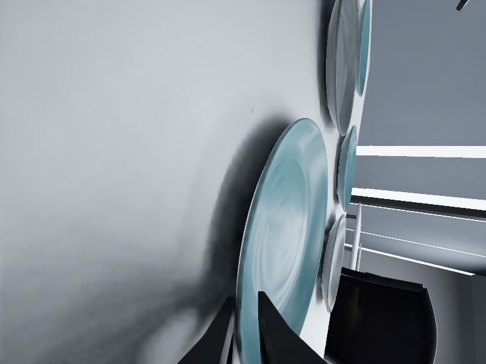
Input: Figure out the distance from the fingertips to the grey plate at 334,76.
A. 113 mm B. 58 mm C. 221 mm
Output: C. 221 mm
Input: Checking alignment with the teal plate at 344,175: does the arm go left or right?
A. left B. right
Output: B. right
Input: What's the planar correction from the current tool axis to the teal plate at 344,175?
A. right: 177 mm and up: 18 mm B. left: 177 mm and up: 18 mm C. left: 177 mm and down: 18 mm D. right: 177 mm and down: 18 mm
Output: A. right: 177 mm and up: 18 mm
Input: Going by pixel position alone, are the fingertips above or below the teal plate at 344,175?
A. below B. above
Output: A. below
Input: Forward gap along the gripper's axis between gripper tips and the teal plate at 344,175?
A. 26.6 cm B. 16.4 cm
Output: A. 26.6 cm
